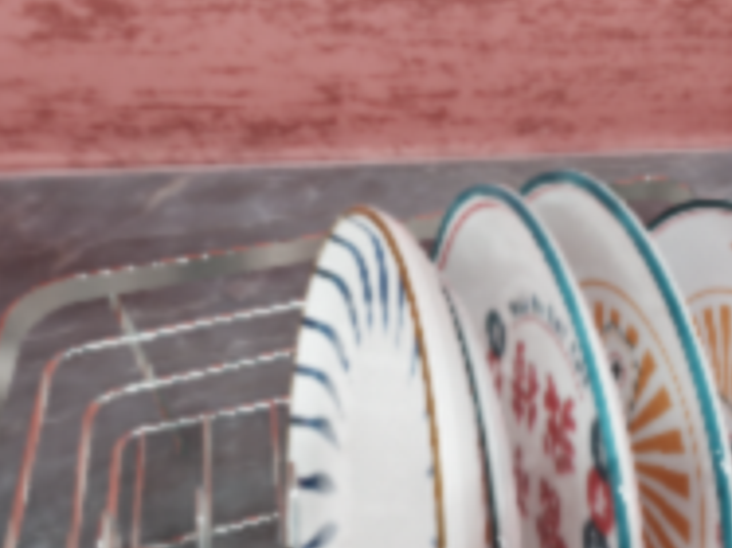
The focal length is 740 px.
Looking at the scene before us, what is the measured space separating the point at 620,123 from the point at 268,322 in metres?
0.305

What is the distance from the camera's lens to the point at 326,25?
1.687 feet

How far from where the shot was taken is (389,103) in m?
0.558

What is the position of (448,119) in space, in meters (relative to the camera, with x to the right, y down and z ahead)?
(0.069, -0.120, 0.563)

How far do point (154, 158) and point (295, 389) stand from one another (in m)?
0.330

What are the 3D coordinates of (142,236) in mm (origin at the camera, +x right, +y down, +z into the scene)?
(-133, -27, 535)

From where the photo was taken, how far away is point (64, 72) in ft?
1.854

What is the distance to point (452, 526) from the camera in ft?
0.520

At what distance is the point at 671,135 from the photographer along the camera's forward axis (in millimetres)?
553

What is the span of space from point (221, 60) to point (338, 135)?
0.096m

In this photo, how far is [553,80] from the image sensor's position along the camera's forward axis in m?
0.527

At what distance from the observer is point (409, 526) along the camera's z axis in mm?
221

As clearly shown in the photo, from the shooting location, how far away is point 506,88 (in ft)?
1.760

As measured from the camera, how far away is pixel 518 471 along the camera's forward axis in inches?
10.74

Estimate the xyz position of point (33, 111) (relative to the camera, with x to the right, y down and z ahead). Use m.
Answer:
(-0.218, -0.117, 0.594)

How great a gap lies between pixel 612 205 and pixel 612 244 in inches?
1.31
